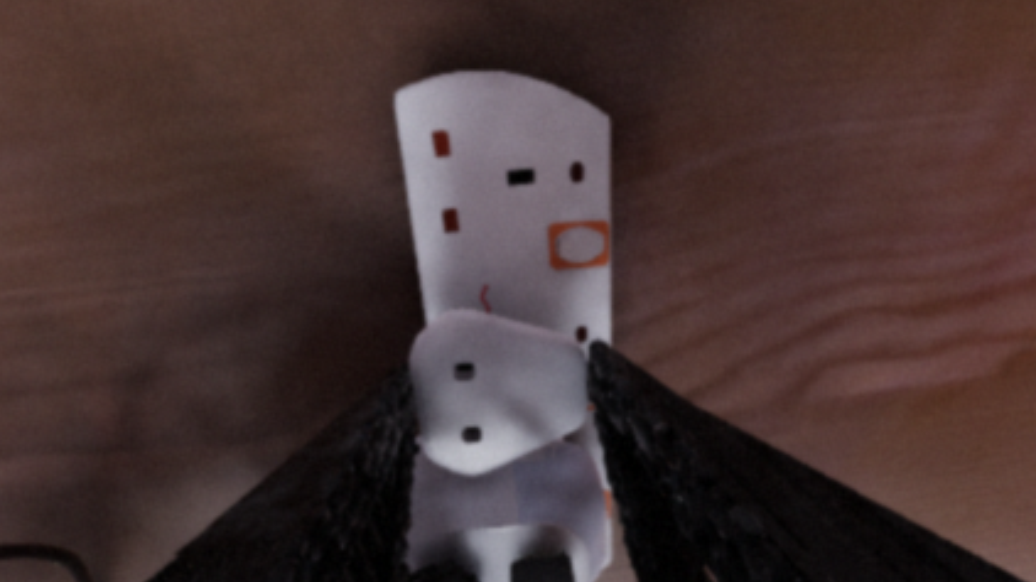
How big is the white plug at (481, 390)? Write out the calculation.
True size ~ 4.4 cm
Edge pixels: (415, 390), (586, 390)
Size in pixels = 586 - 415 = 171 px
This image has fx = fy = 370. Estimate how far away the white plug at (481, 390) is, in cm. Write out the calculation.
Distance = focal length * true size / size in pixels = 370 * 4.4 / 171 = 9.5 cm
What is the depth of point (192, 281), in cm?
13.3
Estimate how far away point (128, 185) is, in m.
0.123
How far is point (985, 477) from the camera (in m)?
0.195
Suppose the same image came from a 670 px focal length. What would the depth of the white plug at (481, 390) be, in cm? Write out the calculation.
Distance = focal length * true size / size in pixels = 670 * 4.4 / 171 = 17.2 cm
